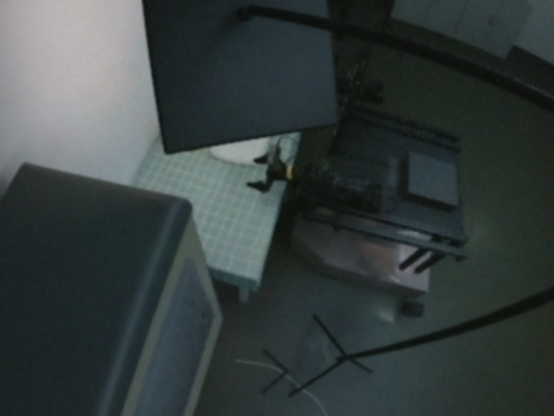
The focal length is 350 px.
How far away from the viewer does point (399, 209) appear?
57.37 inches

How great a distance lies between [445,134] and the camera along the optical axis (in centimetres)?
167.1

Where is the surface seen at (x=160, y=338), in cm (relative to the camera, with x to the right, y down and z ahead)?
(-21.9, 25.5, 60.7)

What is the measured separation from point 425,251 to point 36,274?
1.59m

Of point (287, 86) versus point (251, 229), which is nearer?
point (287, 86)

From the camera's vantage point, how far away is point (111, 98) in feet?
3.35

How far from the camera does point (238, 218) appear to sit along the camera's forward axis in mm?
1346

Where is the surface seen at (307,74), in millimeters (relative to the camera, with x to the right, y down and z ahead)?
(53, -217, 536)

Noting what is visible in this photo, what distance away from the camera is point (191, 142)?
50.6 cm

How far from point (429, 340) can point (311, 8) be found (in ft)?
2.61

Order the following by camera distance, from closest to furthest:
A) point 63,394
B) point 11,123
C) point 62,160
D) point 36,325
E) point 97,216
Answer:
point 63,394 < point 36,325 < point 97,216 < point 11,123 < point 62,160

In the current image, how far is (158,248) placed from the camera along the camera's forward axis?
21.15 inches

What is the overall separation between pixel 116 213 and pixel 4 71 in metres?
0.44

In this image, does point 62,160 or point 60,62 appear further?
point 62,160

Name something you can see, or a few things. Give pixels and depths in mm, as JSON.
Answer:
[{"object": "dark grey box", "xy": [68, 385], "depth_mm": 411}]

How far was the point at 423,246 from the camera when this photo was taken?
1.36 metres

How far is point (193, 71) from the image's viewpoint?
0.47m

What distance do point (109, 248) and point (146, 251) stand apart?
63 mm
